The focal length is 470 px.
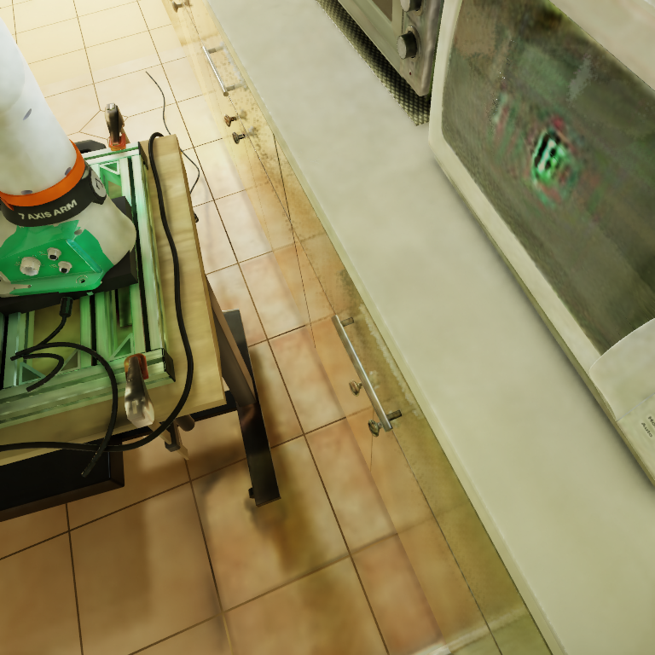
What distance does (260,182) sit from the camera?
122.7 centimetres

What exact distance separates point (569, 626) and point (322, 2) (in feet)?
3.359

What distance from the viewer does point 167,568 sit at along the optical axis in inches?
50.44

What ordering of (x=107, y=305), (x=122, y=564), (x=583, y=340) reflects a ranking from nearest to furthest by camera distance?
(x=583, y=340) < (x=107, y=305) < (x=122, y=564)

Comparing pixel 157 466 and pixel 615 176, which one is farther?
pixel 157 466

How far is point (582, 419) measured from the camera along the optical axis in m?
0.475

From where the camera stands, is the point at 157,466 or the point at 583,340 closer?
the point at 583,340

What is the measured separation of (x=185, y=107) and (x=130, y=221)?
5.851 ft

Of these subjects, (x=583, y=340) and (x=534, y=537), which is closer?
(x=534, y=537)

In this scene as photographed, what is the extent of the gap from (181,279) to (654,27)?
67.8 cm

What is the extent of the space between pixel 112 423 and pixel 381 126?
575 millimetres

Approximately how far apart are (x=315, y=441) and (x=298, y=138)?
95.0 centimetres

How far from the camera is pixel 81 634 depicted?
121.8 centimetres

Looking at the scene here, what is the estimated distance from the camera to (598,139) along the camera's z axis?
0.358 meters

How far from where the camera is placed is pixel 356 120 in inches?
28.56

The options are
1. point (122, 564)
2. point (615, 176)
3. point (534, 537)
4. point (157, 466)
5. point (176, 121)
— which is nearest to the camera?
point (615, 176)

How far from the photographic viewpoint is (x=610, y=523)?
16.80 inches

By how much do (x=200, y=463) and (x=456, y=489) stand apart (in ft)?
3.514

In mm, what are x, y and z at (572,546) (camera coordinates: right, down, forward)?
(217, 194, 420)

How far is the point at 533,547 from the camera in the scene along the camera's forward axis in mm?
421

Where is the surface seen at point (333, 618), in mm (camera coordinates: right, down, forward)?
(16, 736, 1197)

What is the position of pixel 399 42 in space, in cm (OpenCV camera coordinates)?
(9.8, -38.9, 64.7)

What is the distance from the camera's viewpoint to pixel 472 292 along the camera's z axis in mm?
557
